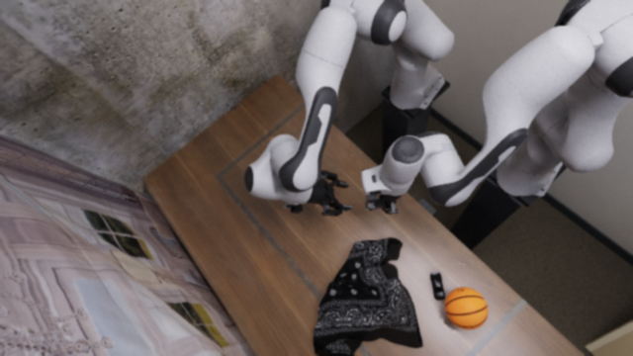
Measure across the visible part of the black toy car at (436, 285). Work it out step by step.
True size ≈ 8.6 cm
Edges: (434, 272), (440, 300)
Size in pixels = √((440 - 434)² + (300 - 272)²) = 29 px
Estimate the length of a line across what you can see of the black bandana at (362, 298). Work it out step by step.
True size ≈ 30.1 cm
Edges: (356, 242), (367, 341)
Size in pixels = √((367 - 356)² + (341 - 242)²) = 100 px
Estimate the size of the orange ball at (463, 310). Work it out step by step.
True size ≈ 11.3 cm
Edges: (452, 322), (480, 294)
Size in pixels = √((480 - 452)² + (322 - 294)²) = 40 px
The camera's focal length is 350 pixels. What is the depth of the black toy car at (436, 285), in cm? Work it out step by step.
Distance from the camera = focal length × true size / size in pixels = 350 × 8.6 / 29 = 103.8 cm
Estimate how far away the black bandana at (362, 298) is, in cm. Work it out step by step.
Distance from the camera = focal length × true size / size in pixels = 350 × 30.1 / 100 = 105.3 cm
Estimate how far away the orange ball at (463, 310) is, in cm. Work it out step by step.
Distance from the camera = focal length × true size / size in pixels = 350 × 11.3 / 40 = 98.9 cm
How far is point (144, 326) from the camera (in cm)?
62.9
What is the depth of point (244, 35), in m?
1.316
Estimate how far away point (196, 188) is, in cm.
140.9
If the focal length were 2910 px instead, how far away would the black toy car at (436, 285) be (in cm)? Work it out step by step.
Distance from the camera = focal length × true size / size in pixels = 2910 × 8.6 / 29 = 863.0 cm
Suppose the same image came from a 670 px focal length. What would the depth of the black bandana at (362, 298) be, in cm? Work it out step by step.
Distance from the camera = focal length × true size / size in pixels = 670 × 30.1 / 100 = 201.7 cm
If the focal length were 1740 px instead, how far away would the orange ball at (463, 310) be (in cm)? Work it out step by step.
Distance from the camera = focal length × true size / size in pixels = 1740 × 11.3 / 40 = 491.6 cm
